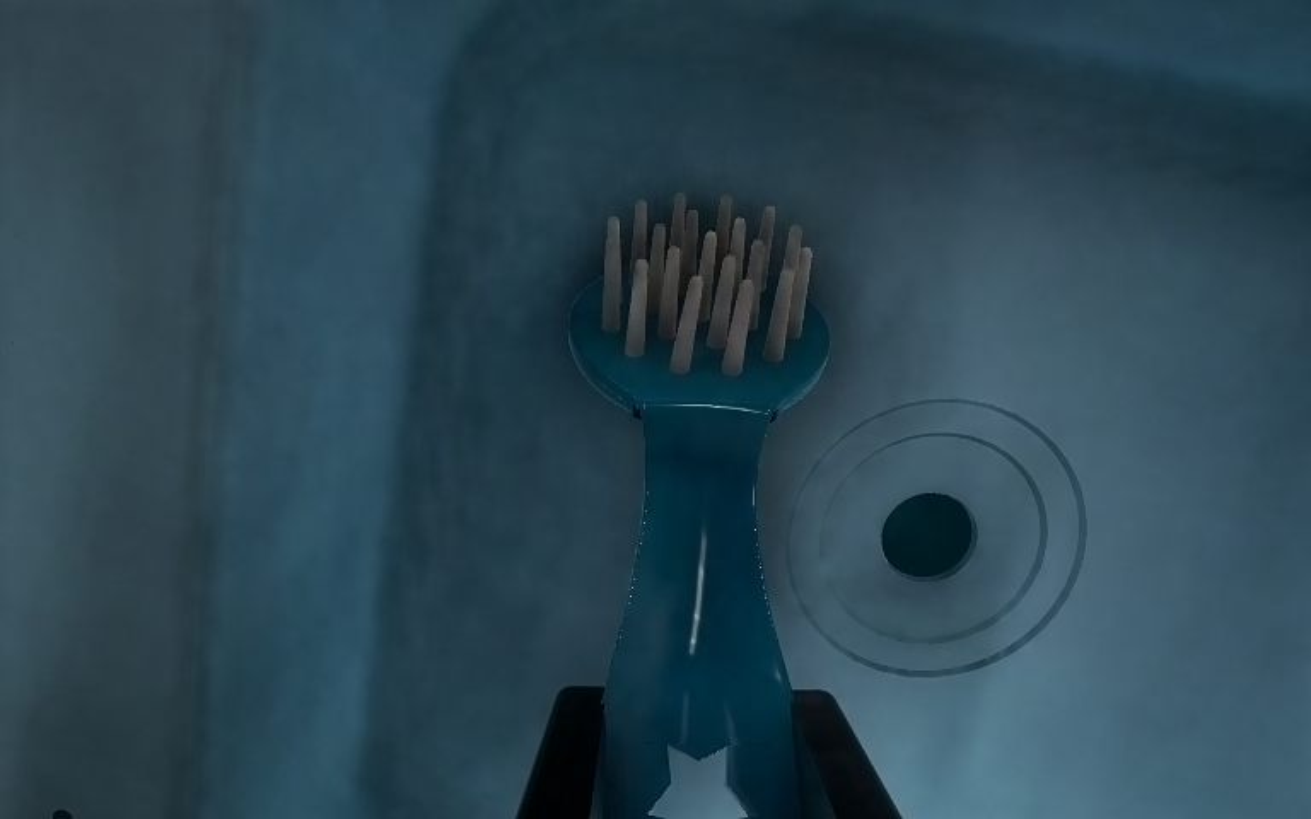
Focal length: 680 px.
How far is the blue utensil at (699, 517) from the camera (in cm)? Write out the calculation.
Actual size: about 6.8 cm
Edge pixels: (699, 259), (699, 762)
Size in pixels = 762 - 259 = 503 px
Depth = focal length * actual size / size in pixels = 680 * 6.8 / 503 = 9.2 cm
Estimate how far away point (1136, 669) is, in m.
0.135
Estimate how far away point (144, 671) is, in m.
0.071
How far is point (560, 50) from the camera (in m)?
0.112
